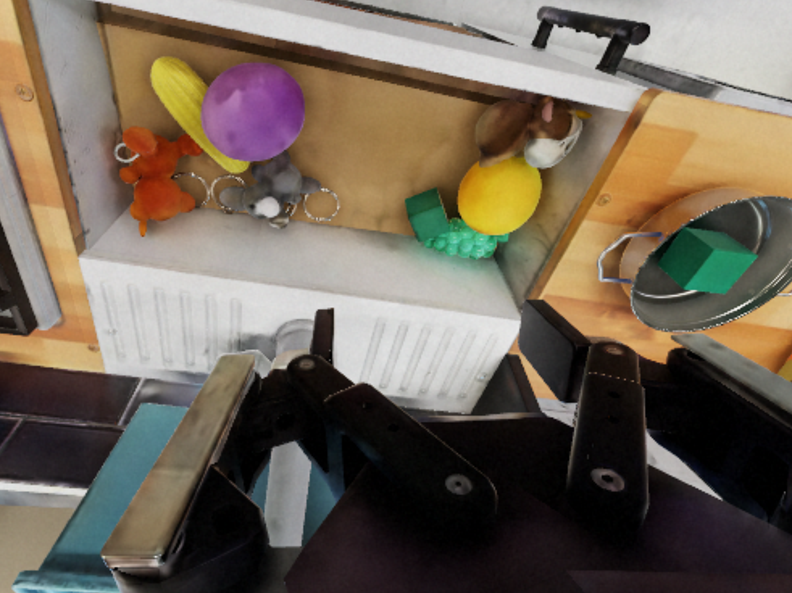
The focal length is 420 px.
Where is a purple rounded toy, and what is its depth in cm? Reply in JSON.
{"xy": [239, 121], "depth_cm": 25.9}
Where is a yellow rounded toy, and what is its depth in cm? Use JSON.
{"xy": [491, 197], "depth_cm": 29.6}
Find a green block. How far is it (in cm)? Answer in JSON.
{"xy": [694, 255], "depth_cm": 25.7}
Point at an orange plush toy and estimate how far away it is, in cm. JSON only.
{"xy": [157, 152], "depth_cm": 30.5}
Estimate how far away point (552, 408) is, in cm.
36.9
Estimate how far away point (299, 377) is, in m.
0.11
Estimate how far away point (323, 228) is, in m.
0.38
